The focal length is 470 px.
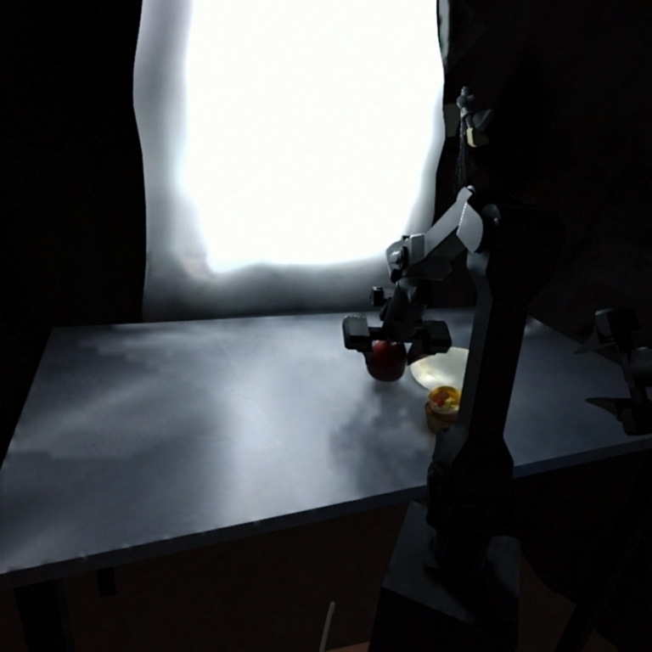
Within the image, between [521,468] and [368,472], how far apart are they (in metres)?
0.245

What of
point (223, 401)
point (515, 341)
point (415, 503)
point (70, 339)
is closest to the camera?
point (515, 341)

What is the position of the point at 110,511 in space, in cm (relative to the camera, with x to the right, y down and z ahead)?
(-25.5, 22.0, 55.5)

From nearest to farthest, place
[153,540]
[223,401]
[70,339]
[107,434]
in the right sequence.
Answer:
[153,540], [107,434], [223,401], [70,339]

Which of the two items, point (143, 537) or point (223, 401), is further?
point (223, 401)

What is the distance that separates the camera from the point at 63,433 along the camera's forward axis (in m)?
0.672

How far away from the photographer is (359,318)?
811mm

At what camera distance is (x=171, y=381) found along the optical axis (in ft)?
2.707

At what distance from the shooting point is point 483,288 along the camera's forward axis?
0.457 m

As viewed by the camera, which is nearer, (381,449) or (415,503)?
(415,503)

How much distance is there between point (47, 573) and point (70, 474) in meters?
0.136

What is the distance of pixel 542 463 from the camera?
73.2 centimetres

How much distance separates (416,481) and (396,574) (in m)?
0.155

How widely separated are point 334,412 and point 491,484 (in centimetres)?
34.0

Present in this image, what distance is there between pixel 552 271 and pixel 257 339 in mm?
683

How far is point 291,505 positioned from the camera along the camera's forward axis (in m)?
0.593

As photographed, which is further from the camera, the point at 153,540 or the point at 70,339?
the point at 70,339

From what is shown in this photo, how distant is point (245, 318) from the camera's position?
1105mm

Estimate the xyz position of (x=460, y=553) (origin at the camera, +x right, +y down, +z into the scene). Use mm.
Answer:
(143, 241, 498)

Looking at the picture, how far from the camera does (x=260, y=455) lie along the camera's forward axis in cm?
67.3

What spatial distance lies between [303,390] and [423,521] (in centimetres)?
32.5

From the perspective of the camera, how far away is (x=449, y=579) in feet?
1.688

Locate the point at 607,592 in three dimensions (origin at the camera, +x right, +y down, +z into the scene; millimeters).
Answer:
(652, 618, 1085)
